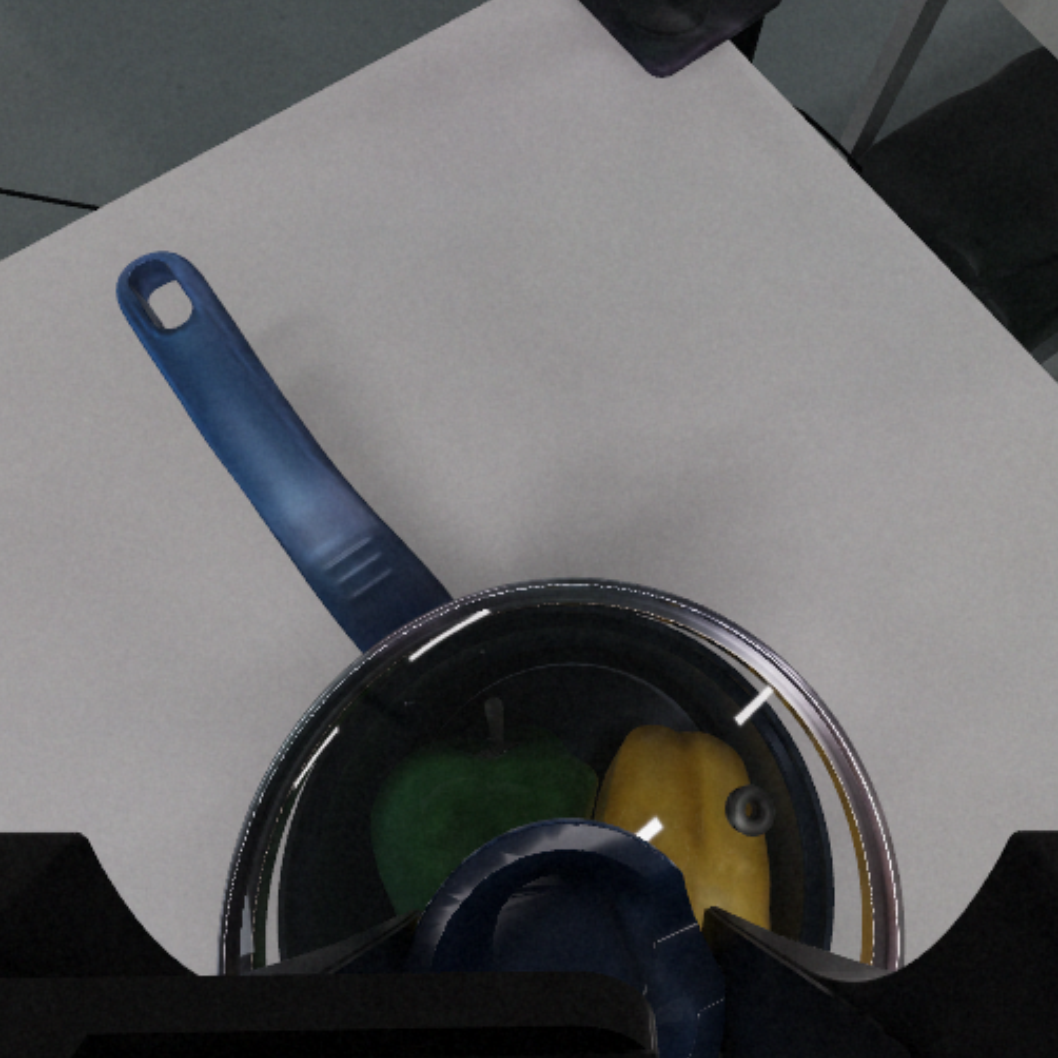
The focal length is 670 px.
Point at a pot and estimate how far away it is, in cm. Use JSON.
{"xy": [239, 414], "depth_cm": 22.1}
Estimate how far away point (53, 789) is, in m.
0.283
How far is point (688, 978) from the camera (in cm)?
12.7
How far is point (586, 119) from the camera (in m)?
0.376
